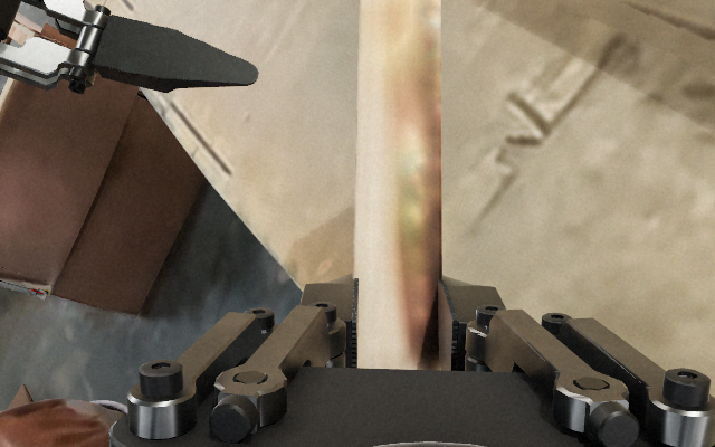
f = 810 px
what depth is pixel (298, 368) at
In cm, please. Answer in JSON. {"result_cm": 14.1}
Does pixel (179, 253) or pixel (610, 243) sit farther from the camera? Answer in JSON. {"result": "pixel (179, 253)"}
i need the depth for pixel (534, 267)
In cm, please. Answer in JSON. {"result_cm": 30.9}
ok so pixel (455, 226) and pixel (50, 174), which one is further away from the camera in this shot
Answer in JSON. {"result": "pixel (50, 174)"}
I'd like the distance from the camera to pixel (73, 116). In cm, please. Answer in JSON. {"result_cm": 143.5}
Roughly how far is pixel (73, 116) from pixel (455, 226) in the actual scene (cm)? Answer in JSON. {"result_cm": 124.0}
